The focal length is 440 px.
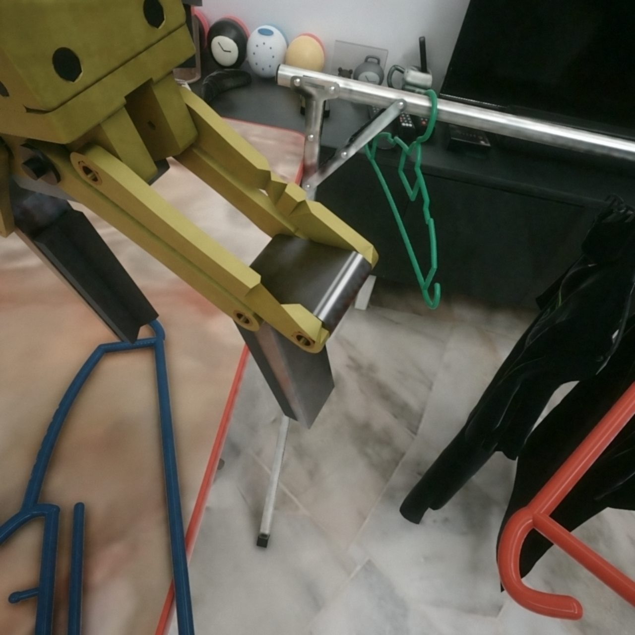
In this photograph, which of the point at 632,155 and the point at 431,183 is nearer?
the point at 632,155

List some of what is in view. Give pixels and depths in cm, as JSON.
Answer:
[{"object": "empty red hanger", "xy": [561, 480], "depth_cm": 18.3}, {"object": "metal clothes rack", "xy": [322, 83], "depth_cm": 51.7}, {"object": "blue hanger", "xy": [169, 464], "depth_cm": 28.3}, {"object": "black garment", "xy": [511, 398], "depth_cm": 58.1}]

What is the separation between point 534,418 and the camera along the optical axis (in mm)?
590

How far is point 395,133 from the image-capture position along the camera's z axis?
110.0 centimetres

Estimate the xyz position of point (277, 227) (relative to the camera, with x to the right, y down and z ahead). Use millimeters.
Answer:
(-11, -25, 123)

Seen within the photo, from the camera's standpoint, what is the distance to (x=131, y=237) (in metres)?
0.110

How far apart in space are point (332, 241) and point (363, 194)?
1001 mm

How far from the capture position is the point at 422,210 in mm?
1076

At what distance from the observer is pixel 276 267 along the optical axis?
115mm

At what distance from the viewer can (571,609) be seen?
15.4 centimetres

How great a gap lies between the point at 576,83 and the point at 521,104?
126 mm

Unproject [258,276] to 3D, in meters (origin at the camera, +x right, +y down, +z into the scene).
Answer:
(-0.013, -0.009, 0.100)

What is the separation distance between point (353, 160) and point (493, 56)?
1.411 ft

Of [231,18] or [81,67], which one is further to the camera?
[231,18]

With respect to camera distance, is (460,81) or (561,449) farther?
(460,81)

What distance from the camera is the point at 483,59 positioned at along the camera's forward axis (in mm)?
1065

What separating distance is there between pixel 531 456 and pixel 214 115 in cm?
111.4

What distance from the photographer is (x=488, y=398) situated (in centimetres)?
60.2
